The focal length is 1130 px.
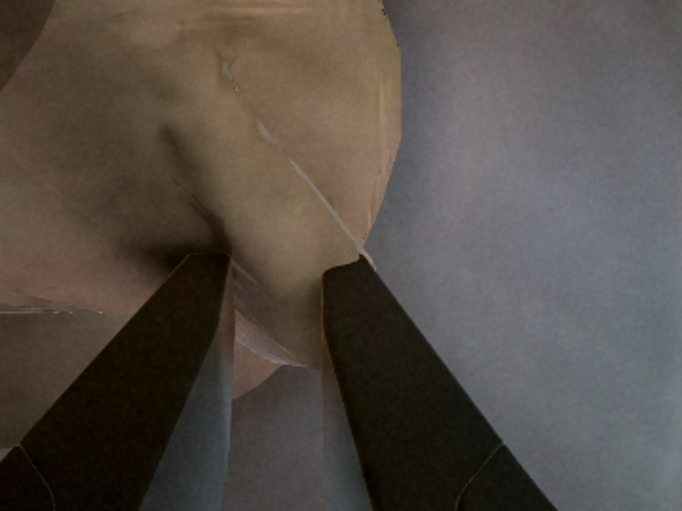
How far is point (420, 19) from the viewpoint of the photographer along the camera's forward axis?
0.130m

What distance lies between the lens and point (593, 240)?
126 millimetres

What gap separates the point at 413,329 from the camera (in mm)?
97

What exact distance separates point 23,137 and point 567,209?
2.38 inches

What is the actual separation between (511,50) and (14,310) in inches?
2.70

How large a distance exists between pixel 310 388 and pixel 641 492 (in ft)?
0.173

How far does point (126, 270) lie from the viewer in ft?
0.395

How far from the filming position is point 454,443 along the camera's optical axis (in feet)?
0.270

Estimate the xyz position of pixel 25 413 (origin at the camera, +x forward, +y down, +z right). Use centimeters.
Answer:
(15.7, 2.2, -4.4)

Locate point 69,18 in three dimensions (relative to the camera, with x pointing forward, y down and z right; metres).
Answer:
(0.109, -0.023, -0.027)

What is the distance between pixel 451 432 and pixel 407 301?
2.66 inches

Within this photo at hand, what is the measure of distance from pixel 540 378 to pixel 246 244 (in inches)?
1.87

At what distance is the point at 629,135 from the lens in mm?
116

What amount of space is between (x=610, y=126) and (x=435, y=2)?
0.025 metres

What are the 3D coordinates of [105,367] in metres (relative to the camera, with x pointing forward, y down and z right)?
(0.091, 0.009, -0.019)

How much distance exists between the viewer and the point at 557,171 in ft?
0.413

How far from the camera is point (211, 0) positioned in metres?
0.110

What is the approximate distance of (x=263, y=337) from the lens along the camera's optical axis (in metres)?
0.117
